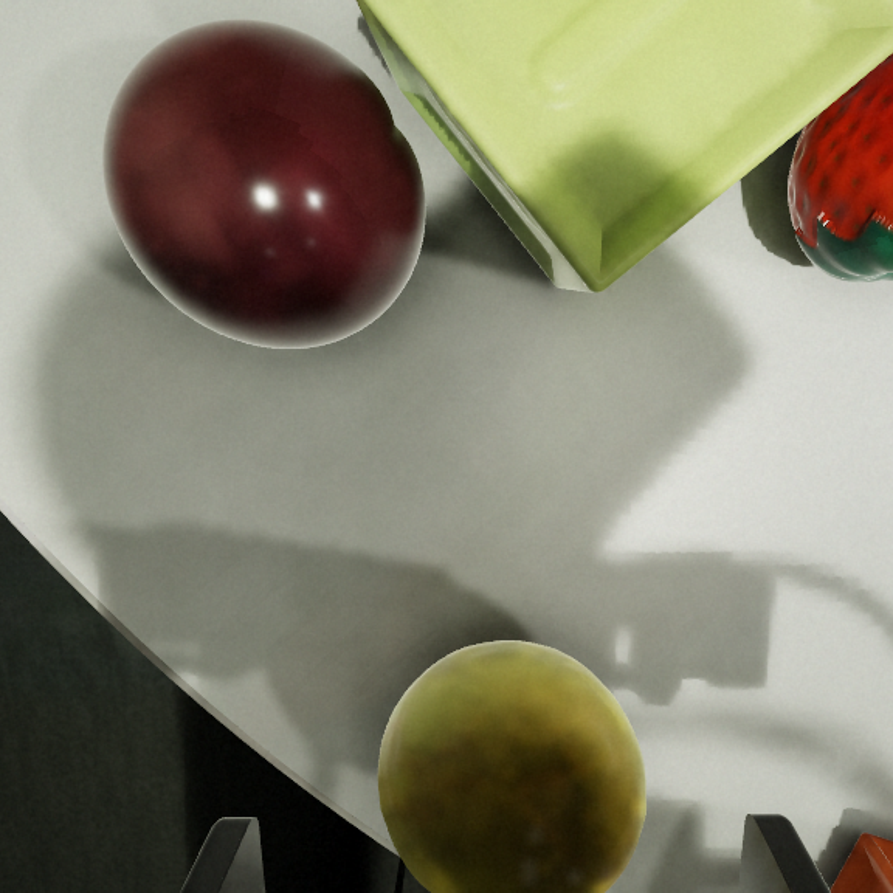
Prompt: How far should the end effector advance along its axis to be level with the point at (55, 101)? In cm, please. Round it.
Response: I'd say 4 cm.

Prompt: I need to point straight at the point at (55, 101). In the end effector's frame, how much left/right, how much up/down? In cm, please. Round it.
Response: Move the gripper 9 cm left and 14 cm up.

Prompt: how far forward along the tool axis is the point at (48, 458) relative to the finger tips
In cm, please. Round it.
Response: 4 cm forward.

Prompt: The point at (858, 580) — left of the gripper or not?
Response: no

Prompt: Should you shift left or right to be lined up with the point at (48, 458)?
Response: Left, I think.

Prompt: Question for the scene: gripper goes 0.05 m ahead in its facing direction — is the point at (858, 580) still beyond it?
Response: no

